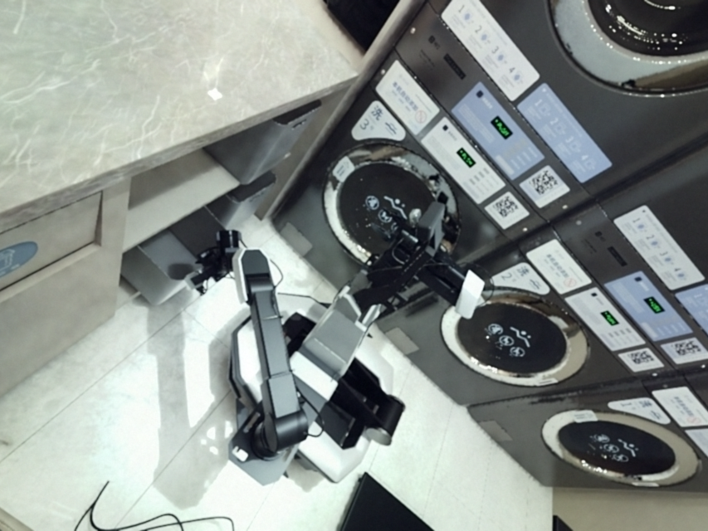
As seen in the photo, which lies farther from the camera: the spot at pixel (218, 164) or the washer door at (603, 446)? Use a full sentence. Of the pair the spot at pixel (218, 164) and the washer door at (603, 446), the one farther out is the washer door at (603, 446).
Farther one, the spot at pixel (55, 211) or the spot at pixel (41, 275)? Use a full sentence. In terms of distance to the camera, between the spot at pixel (55, 211) and the spot at pixel (41, 275) the larger belongs to the spot at pixel (41, 275).
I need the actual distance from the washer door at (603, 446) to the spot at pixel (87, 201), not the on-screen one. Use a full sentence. From the washer door at (603, 446) to the spot at pixel (87, 201) it is 206.2 cm.
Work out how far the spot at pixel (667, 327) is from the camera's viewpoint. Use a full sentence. The distance from the camera to the spot at pixel (667, 327) is 102.4 cm.
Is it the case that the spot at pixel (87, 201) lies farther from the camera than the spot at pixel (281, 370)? No.
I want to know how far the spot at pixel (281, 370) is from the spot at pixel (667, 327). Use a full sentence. The spot at pixel (281, 370) and the spot at pixel (667, 327) are 120.3 cm apart.
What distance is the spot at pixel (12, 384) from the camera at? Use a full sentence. The spot at pixel (12, 384) is at a depth of 88.8 cm.
